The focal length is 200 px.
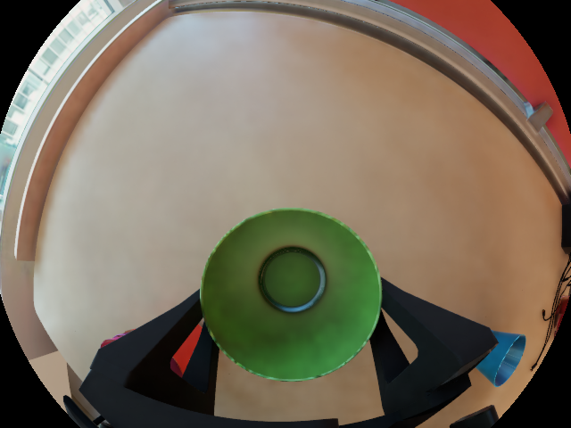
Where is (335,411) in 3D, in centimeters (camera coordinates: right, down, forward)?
(6.7, 26.1, 17.3)

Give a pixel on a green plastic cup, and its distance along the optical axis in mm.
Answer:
(266, 294), 155 mm

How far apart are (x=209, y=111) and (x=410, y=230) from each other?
0.979ft

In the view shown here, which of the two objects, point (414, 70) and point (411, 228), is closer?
point (411, 228)

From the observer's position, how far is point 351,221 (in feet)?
0.694

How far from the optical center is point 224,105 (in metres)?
0.241

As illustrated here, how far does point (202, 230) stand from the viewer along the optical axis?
216mm

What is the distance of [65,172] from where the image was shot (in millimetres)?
247

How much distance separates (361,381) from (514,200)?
1.318 ft

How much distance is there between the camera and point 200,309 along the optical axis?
77 millimetres

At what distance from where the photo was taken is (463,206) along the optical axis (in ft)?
0.680

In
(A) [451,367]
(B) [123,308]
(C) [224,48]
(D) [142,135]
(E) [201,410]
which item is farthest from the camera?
(C) [224,48]

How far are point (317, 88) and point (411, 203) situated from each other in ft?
0.634

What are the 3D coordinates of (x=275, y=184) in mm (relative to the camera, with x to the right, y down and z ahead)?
(-11, -33, 221)

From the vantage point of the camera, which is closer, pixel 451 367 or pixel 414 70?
pixel 451 367

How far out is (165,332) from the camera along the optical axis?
0.052m

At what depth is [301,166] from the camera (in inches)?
8.77

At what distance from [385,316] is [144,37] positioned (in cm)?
76.6
